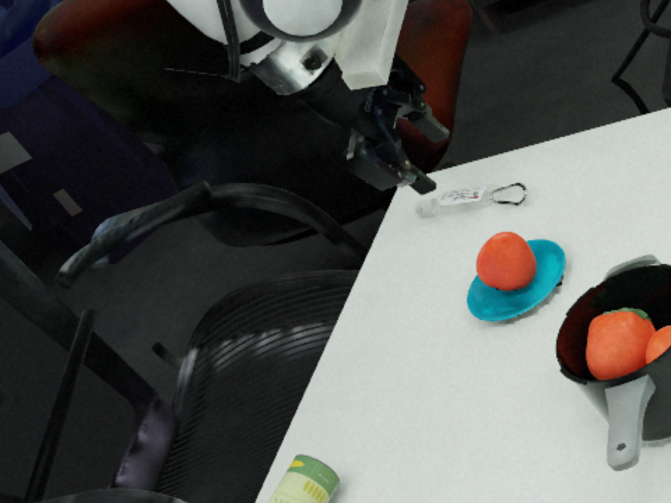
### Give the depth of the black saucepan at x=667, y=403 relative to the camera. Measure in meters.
roughly 1.01 m

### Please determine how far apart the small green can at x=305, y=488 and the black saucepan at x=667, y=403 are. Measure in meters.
roughly 0.33 m

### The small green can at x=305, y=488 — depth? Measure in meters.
roughly 1.20 m

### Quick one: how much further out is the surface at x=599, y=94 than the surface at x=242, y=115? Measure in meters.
roughly 0.70 m

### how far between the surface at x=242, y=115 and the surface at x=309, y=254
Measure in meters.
roughly 0.95 m

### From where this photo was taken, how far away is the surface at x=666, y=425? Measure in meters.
roughly 1.03 m

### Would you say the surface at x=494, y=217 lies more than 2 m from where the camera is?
no

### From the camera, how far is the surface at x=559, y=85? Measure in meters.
roughly 3.10 m

